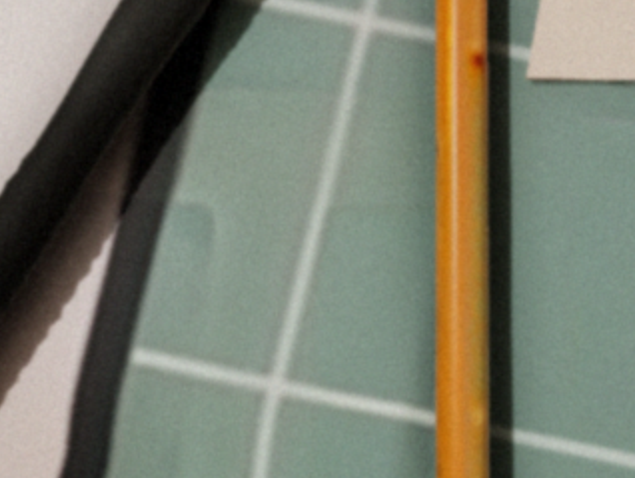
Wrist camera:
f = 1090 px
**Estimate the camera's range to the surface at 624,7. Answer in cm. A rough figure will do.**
16 centimeters

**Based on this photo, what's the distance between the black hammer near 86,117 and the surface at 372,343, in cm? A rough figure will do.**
5 centimeters

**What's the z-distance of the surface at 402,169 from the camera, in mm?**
163 millimeters

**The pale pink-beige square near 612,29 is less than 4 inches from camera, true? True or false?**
false

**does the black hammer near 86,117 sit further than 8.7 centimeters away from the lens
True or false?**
true

